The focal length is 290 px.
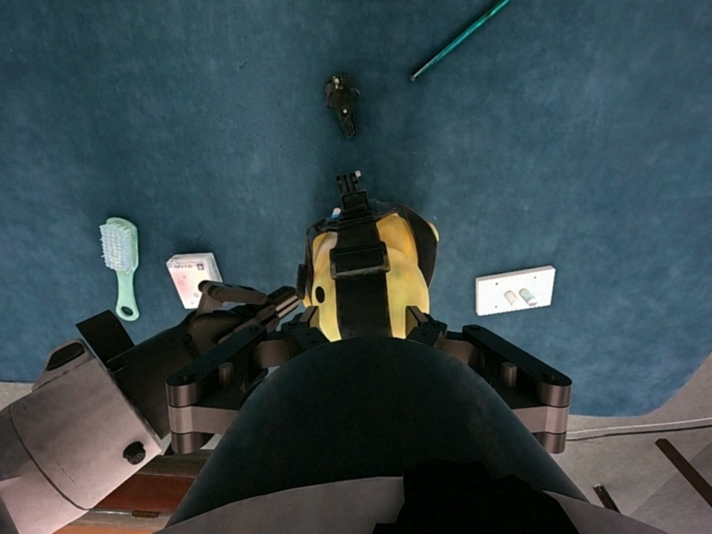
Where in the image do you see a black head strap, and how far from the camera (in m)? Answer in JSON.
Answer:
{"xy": [370, 306], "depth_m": 0.185}

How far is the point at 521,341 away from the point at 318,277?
0.387 m

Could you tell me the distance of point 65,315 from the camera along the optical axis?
436 mm

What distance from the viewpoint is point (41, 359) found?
1.575 ft

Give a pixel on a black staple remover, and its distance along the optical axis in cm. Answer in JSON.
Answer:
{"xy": [343, 100], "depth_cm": 27.1}

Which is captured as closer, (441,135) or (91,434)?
(91,434)

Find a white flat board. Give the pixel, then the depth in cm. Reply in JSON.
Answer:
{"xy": [499, 291], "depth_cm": 39.8}

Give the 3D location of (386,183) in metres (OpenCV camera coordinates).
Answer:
(0.036, -0.098, 0.339)

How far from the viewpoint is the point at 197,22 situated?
0.882 feet

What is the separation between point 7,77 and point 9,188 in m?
0.128

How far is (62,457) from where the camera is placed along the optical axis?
16.9cm

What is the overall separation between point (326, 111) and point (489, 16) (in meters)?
0.170

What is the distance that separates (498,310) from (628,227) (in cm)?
18.6

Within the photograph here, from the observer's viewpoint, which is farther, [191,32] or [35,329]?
[35,329]

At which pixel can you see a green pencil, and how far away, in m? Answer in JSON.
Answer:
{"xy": [433, 60], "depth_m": 0.276}

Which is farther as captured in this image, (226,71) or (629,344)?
(629,344)

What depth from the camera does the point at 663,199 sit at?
1.136ft

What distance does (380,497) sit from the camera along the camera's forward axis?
20mm

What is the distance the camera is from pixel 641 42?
10.79 inches

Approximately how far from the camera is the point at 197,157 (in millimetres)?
326

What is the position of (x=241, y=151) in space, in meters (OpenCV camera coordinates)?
(-0.128, -0.129, 0.323)

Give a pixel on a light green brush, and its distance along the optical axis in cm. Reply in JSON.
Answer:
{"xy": [115, 249], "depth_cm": 36.3}
